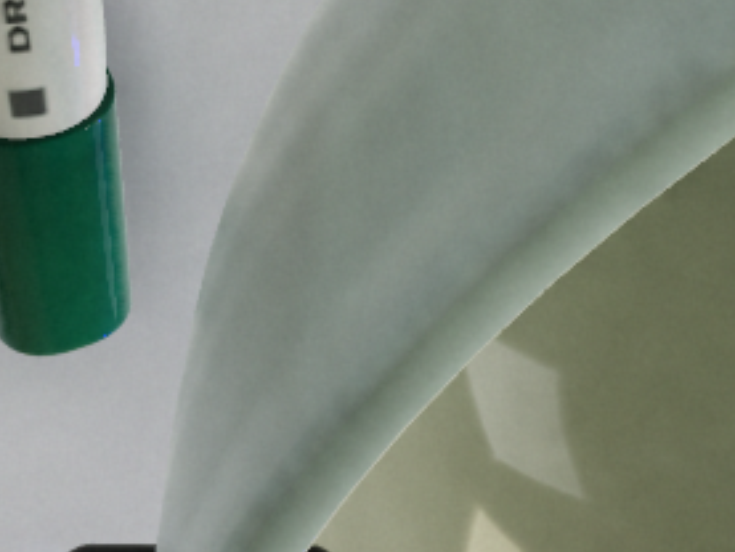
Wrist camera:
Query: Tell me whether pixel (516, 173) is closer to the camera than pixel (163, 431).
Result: yep
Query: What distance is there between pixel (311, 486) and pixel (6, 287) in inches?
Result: 5.5 inches
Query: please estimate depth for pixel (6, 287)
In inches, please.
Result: 8.4 inches
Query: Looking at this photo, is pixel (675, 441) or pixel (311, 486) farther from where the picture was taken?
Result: pixel (675, 441)
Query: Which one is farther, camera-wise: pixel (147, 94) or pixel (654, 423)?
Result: pixel (147, 94)
